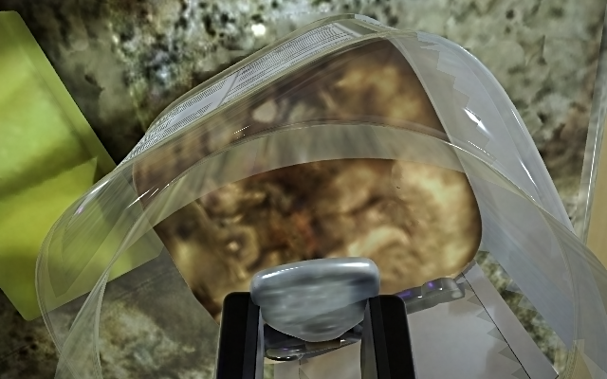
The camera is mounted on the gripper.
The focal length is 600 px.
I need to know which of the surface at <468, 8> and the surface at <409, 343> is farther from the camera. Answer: The surface at <468, 8>
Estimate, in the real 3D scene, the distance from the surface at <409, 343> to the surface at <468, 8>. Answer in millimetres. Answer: 181 mm
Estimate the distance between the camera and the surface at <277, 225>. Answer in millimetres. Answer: 223 mm
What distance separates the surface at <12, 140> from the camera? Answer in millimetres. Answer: 238 mm
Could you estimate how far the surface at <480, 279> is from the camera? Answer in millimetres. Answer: 229 mm
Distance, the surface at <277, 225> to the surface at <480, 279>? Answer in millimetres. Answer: 80 mm
